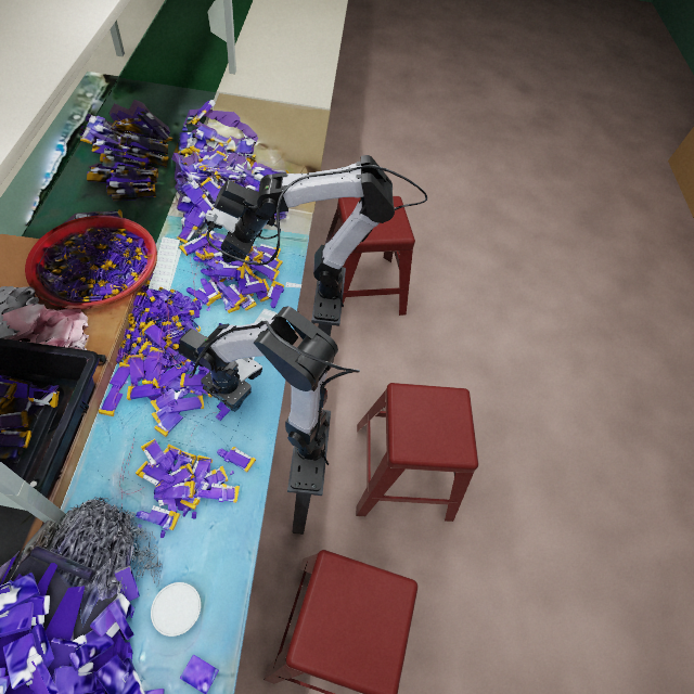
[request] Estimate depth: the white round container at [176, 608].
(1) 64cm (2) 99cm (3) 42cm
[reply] 2
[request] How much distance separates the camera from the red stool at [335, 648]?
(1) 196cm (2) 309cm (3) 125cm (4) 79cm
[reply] 3
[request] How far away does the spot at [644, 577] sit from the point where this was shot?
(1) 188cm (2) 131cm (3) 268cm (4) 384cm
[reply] 1
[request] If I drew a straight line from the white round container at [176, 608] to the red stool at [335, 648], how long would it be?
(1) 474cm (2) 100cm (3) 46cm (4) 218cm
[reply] 3
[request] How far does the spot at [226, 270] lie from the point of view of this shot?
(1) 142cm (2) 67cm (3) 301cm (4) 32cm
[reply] 1
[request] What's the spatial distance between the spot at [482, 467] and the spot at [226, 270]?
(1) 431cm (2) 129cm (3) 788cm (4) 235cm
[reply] 2
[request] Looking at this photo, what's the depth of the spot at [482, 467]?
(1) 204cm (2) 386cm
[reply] 1
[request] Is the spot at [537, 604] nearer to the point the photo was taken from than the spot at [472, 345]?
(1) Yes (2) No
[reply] 1
